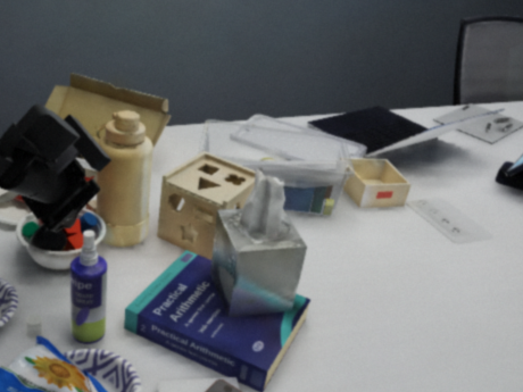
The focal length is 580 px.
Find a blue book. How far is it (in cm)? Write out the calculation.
Pixel: (179, 327)
Edge pixels: (151, 283), (288, 347)
Size in pixels = √((288 - 151)² + (347 - 283)²) = 151 px
Physical size ≈ 24.4 cm
Depth = focal length · physical size / size in pixels = 580 · 24.4 / 151 = 93.7 cm
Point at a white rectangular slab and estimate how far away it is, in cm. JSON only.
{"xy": [185, 388], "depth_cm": 81.2}
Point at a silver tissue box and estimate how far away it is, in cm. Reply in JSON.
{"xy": [248, 270], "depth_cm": 86.1}
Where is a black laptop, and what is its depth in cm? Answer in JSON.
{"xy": [403, 131], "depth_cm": 174.7}
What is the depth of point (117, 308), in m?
0.952
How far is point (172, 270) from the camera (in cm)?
98.8
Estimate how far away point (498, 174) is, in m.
1.538
